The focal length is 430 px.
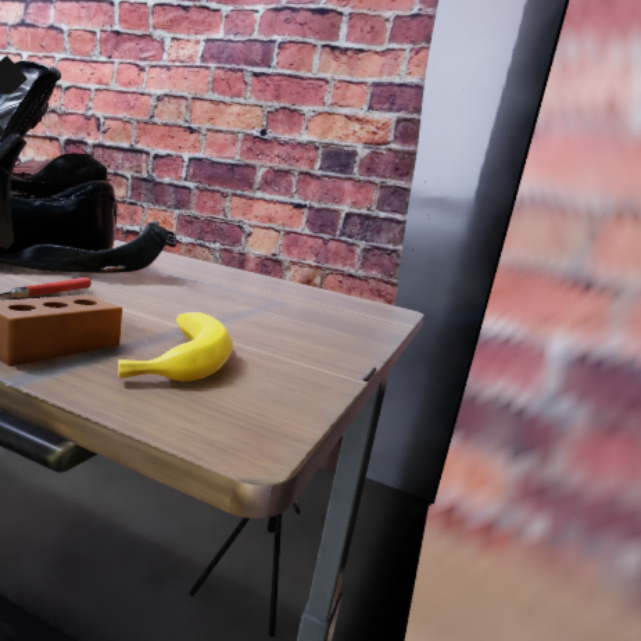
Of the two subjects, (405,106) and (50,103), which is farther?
(50,103)

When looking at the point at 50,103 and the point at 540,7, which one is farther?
the point at 540,7

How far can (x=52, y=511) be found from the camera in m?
1.350

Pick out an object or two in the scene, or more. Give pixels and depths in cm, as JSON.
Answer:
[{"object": "orange brick block", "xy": [60, 335], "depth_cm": 37.0}, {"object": "red handled utensil", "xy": [58, 289], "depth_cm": 56.2}, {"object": "yellow banana", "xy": [185, 366], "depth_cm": 36.0}]

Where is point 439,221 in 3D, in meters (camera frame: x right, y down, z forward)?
(0.436, -0.365, 1.586)

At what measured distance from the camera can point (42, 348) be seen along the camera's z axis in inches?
14.15

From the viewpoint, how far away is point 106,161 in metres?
1.157

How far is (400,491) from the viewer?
1794mm

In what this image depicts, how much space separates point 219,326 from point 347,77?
0.787m

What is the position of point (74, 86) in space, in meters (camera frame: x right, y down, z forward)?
(-0.660, -0.627, 1.143)

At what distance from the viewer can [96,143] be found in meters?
1.150

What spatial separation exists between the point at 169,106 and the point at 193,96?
7.0cm

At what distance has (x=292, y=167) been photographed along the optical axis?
3.347 feet

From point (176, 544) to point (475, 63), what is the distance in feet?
6.026

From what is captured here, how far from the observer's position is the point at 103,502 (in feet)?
4.675

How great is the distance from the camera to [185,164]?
1092 millimetres

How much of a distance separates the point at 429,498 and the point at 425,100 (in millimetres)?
1530

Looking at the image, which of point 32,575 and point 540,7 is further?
point 540,7
